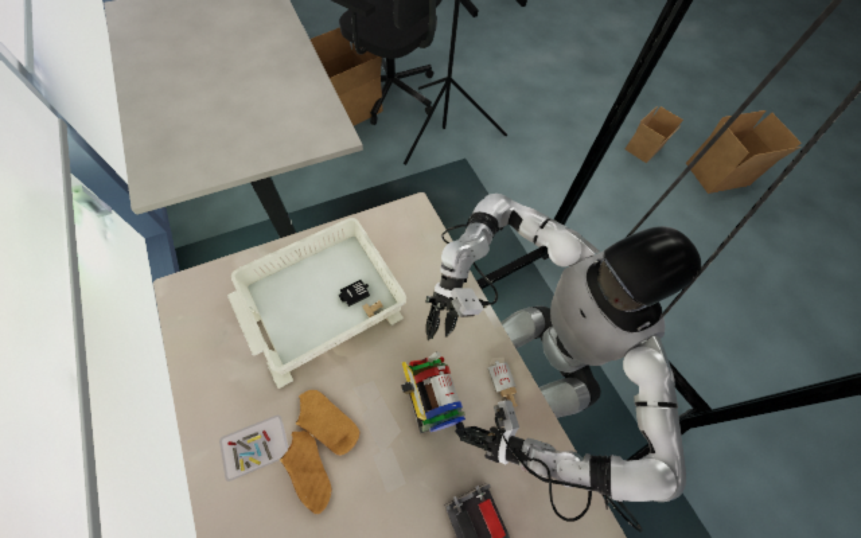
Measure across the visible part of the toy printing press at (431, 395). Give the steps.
True span ≈ 14.8 cm
Edges: (419, 360), (443, 428)
Span in pixels = sqrt((443 - 419)^2 + (428 - 360)^2) = 72 px
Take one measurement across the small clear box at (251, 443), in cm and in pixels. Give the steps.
True span ≈ 9.2 cm
Edges: (245, 427), (261, 467)
Span in pixels = sqrt((261 - 245)^2 + (467 - 427)^2) = 43 px
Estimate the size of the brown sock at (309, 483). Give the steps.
True span ≈ 16.5 cm
Edges: (291, 434), (320, 513)
Span in pixels = sqrt((320 - 291)^2 + (513 - 434)^2) = 84 px
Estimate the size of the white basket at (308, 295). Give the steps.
True span ≈ 35.9 cm
Edges: (245, 336), (381, 259)
Span in pixels = sqrt((381 - 245)^2 + (336 - 259)^2) = 156 px
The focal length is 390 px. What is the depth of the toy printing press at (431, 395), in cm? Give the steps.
Depth = focal length * true span / span in pixels = 390 * 14.8 / 72 = 80.2 cm
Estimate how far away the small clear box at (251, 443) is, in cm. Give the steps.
Depth = focal length * true span / span in pixels = 390 * 9.2 / 43 = 83.4 cm
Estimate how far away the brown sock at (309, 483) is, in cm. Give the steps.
Depth = focal length * true span / span in pixels = 390 * 16.5 / 84 = 76.6 cm
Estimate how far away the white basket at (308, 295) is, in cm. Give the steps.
Depth = focal length * true span / span in pixels = 390 * 35.9 / 156 = 89.8 cm
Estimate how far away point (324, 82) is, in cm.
150.7
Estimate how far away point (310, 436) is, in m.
0.841
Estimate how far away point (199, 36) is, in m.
1.597
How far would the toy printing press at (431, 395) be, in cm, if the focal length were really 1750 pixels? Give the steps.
Depth = focal length * true span / span in pixels = 1750 * 14.8 / 72 = 359.7 cm
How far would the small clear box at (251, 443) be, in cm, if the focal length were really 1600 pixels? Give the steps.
Depth = focal length * true span / span in pixels = 1600 * 9.2 / 43 = 342.3 cm
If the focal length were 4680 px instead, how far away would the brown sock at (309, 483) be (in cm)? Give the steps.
Depth = focal length * true span / span in pixels = 4680 * 16.5 / 84 = 919.3 cm
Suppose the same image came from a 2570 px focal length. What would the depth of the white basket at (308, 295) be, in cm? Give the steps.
Depth = focal length * true span / span in pixels = 2570 * 35.9 / 156 = 591.4 cm
